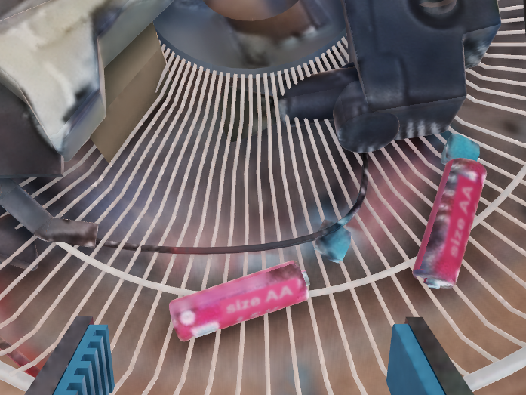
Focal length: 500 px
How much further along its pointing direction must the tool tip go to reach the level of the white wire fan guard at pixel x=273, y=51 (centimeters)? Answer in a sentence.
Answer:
The remaining forward travel before the fingers are even with the white wire fan guard at pixel x=273, y=51 is 10.4 cm.
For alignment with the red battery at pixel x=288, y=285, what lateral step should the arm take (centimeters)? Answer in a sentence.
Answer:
The left/right displacement of the red battery at pixel x=288, y=285 relative to the tool tip is 1.3 cm right.
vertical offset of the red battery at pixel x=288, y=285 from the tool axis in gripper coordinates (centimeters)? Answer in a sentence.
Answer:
In the gripper's own frame, the vertical correction needed to align with the red battery at pixel x=288, y=285 is 1.2 cm down.
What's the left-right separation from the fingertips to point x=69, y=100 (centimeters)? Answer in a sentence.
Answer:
Compared with the fingertips, point x=69, y=100 sits off to the side by 5.5 cm left.
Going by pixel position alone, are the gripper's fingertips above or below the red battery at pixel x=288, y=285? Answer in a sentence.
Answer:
In the picture, the gripper's fingertips are below the red battery at pixel x=288, y=285.
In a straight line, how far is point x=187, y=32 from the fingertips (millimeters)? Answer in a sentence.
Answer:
From the fingertips, the distance to point x=187, y=32 comes to 131 mm.
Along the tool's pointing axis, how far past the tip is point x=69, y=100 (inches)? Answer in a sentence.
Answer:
The forward offset of point x=69, y=100 from the gripper's fingertips along the gripper's axis is 2.5 in.
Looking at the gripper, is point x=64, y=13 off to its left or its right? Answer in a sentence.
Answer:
Relative to my fingers, point x=64, y=13 is on my left.
